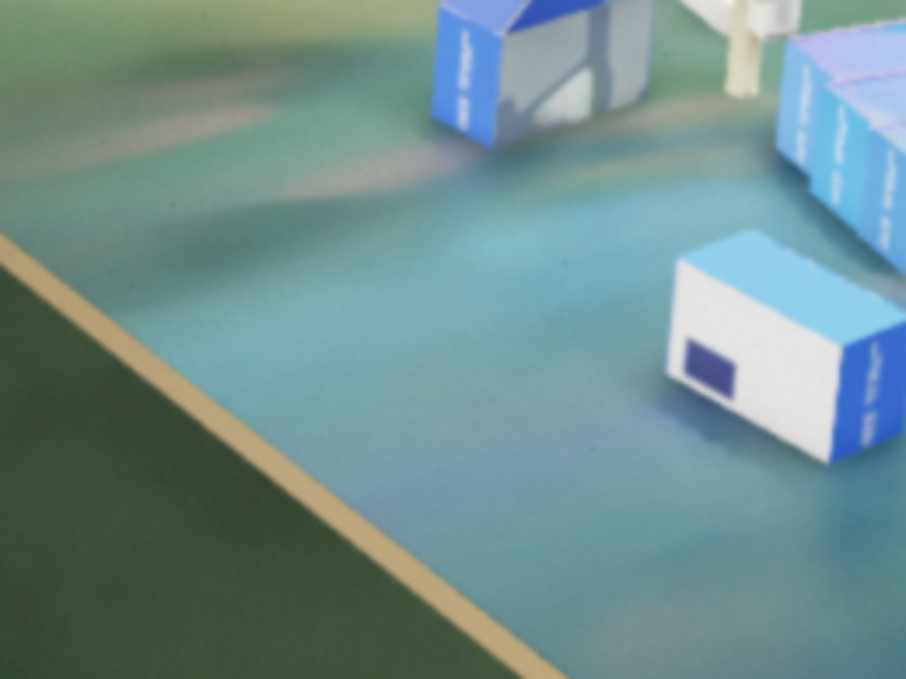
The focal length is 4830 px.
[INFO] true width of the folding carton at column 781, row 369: 0.13 metres
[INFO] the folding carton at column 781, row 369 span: 0.20 metres
